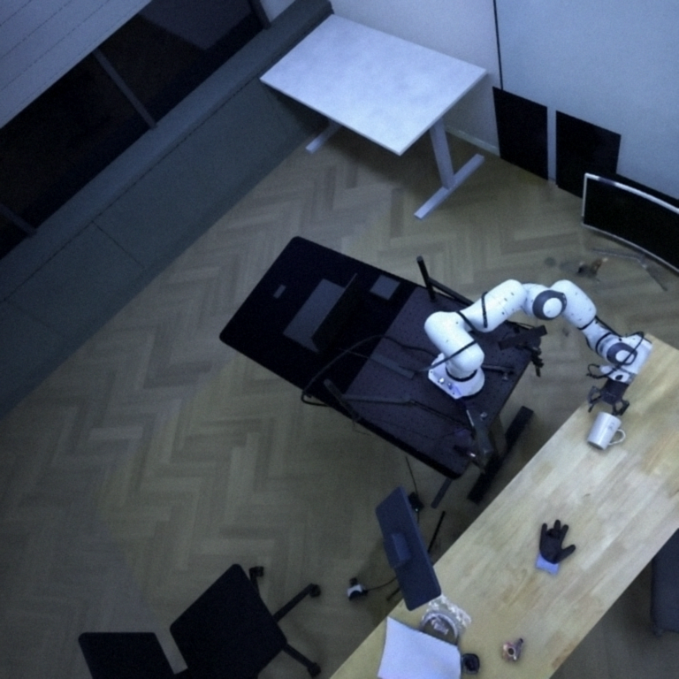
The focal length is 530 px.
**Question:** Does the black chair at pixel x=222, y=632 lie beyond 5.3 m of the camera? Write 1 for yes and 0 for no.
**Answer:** 0

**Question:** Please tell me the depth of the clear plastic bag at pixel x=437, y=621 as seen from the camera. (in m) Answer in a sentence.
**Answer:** The range from the camera to the clear plastic bag at pixel x=437, y=621 is 1.98 m.

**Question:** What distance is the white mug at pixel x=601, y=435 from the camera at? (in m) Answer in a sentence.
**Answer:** From the viewpoint of this photo, the white mug at pixel x=601, y=435 is 2.04 m away.

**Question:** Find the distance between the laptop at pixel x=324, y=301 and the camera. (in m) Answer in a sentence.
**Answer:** From where the picture was taken, the laptop at pixel x=324, y=301 is about 2.59 m away.

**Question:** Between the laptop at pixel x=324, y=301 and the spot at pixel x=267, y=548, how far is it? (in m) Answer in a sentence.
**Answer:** The direct distance between the spot at pixel x=267, y=548 and the laptop at pixel x=324, y=301 works out to 1.49 m.

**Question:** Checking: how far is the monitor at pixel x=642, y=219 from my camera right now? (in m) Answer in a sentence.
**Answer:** The depth at the monitor at pixel x=642, y=219 is 2.83 m.

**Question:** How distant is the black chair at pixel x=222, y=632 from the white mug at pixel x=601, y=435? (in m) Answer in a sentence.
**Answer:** The white mug at pixel x=601, y=435 and the black chair at pixel x=222, y=632 are 1.85 m apart.

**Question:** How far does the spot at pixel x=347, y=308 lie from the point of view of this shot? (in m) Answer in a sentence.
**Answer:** In camera coordinates, the spot at pixel x=347, y=308 has a depth of 2.44 m.

